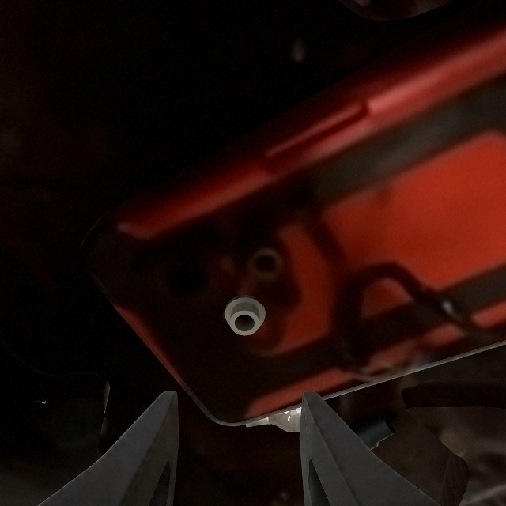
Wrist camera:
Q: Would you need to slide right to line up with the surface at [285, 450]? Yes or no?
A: Yes.
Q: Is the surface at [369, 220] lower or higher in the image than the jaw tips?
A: Higher.
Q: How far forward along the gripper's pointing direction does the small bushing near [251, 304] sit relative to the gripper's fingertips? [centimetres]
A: 3.9 cm.
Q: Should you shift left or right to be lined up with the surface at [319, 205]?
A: Right.
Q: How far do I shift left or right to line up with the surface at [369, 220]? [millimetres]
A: Right: 37 mm.
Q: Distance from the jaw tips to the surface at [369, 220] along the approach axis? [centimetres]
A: 3.9 cm.
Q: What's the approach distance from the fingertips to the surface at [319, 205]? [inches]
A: 1.6 in.
